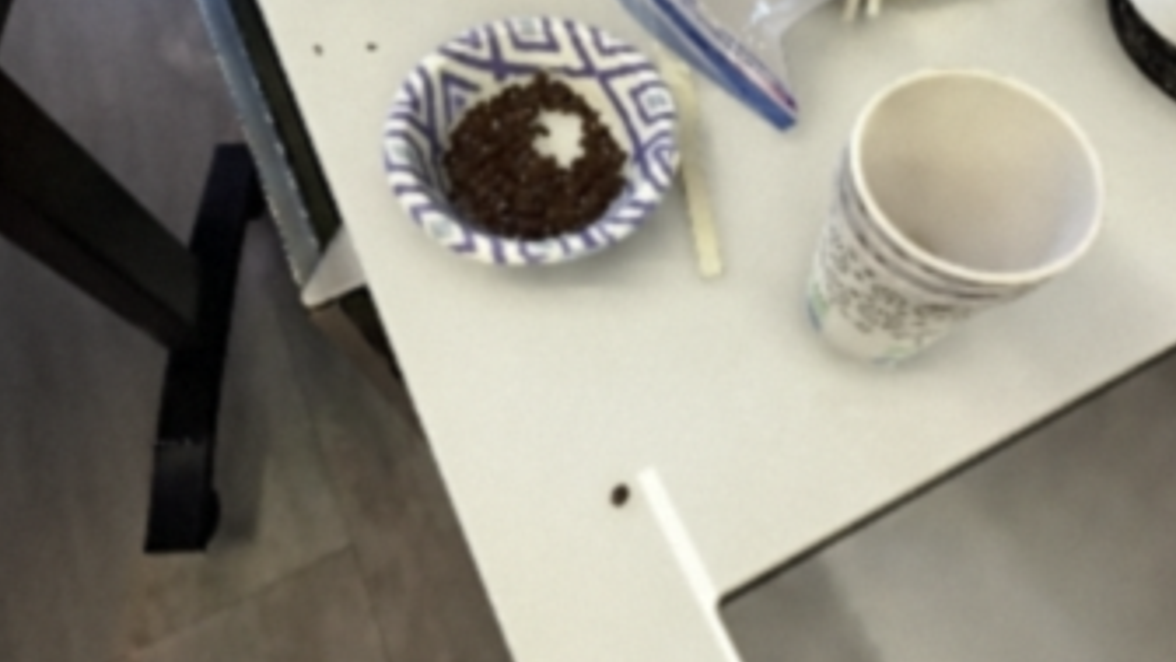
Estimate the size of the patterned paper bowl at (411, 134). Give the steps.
Physical size ~ 14.9 cm
Edge pixels: (385, 140), (678, 140)
Size in the image = 678 - 385 = 293 px
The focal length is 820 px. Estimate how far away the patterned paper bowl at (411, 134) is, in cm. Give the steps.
Depth = focal length * physical size / size in the image = 820 * 14.9 / 293 = 41.7 cm
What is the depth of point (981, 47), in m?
0.492
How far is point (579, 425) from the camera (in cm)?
38.9
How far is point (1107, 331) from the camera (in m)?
0.409
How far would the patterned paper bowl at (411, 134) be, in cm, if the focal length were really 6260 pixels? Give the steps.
Depth = focal length * physical size / size in the image = 6260 * 14.9 / 293 = 318.3 cm
